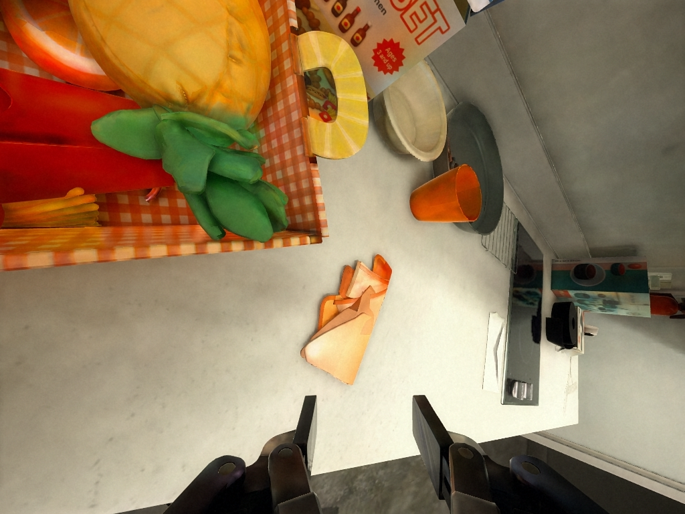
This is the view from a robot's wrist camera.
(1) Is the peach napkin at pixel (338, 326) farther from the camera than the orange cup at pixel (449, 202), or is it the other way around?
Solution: The orange cup.
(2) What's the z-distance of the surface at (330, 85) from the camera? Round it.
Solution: 23 cm.
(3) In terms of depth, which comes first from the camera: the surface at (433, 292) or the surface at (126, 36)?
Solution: The surface at (126, 36).
